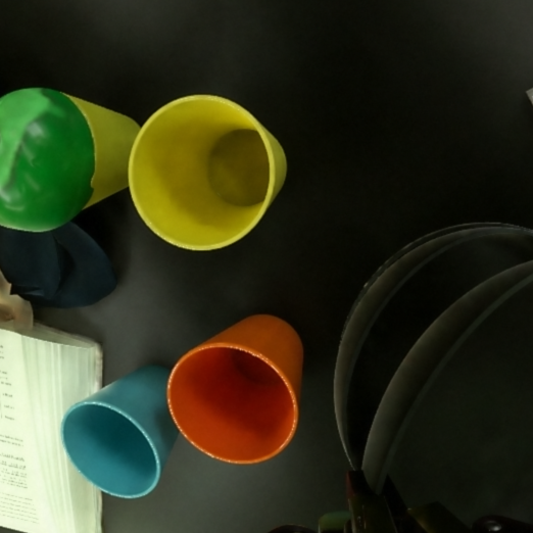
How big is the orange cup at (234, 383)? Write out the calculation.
Actual size ≈ 8.6 cm
Opposite edges: (228, 461), (239, 321)
Size in the image = √((239 − 228)² + (461 − 321)²) = 140 px
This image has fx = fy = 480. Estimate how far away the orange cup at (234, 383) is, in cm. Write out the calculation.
Depth = focal length × actual size ÷ size in the image = 480 × 8.6 ÷ 140 = 29.5 cm
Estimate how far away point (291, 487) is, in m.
0.39
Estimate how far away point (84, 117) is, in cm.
22.1
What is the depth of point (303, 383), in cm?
34.9
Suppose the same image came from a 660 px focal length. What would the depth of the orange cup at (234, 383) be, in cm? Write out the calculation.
Depth = focal length × actual size ÷ size in the image = 660 × 8.6 ÷ 140 = 40.5 cm
